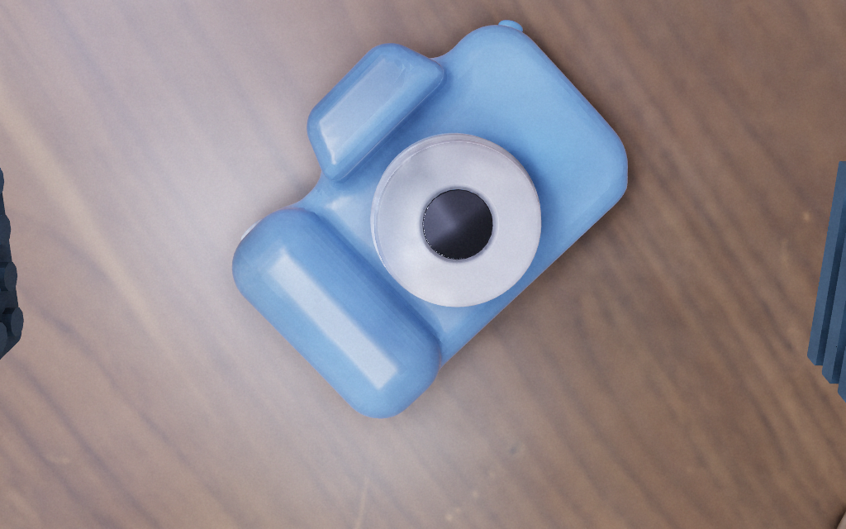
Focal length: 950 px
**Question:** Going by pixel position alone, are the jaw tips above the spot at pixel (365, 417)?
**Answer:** Yes.

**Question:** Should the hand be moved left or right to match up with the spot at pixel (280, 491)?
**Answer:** Left.

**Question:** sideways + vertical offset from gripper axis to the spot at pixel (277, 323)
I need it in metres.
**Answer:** Left by 0.03 m, down by 0.05 m.

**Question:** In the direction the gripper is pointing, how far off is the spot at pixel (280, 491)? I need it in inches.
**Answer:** 4 in.

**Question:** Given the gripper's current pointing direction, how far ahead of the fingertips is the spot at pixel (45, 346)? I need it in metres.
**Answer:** 0.10 m.

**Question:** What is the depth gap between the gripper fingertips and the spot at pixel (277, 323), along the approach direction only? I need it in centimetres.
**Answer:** 8 cm.

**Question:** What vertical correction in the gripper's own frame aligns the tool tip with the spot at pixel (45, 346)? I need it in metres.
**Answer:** Down by 0.06 m.

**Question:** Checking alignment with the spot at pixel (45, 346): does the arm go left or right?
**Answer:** Left.

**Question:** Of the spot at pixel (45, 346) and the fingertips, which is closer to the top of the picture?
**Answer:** The fingertips.

